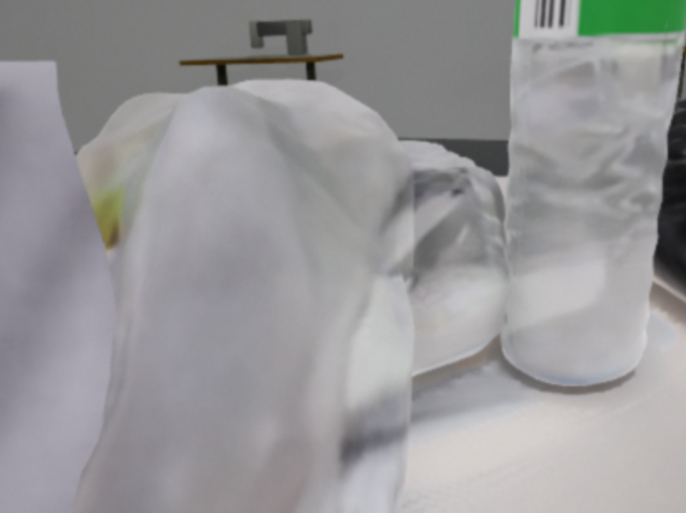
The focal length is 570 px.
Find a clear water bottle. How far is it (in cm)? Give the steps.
Pixel: (563, 263)
Opposite edges: (510, 71), (677, 92)
Span in pixels = √((677 − 510)² + (92 − 71)²) = 168 px
Actual span ≈ 5.5 cm
Distance = focal length × actual span / span in pixels = 570 × 5.5 / 168 = 18.7 cm
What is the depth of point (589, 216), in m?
0.19
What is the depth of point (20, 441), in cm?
12.9
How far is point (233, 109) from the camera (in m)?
0.14
